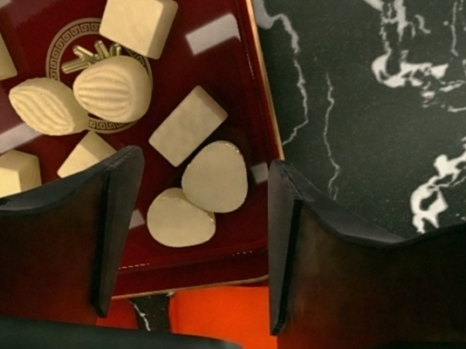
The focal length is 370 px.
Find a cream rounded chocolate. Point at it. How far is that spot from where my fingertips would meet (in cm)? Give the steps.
Where the fingertips would meet: at (208, 147), depth ≈ 14.3 cm
Cream rounded chocolate: at (190, 226), depth ≈ 19.4 cm
Ahead = object depth - fingertip depth = 19.4 - 14.3 = 5.1 cm
Right of the fingertips ≈ -1.0 cm
Down from the fingertips ≈ 3.6 cm
Total distance = √(ahead² + right² + down²) = √(5.1² + (-1.0)² + 3.6²) = 6.3 cm
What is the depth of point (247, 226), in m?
0.206
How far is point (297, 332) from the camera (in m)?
0.097
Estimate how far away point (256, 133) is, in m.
0.185
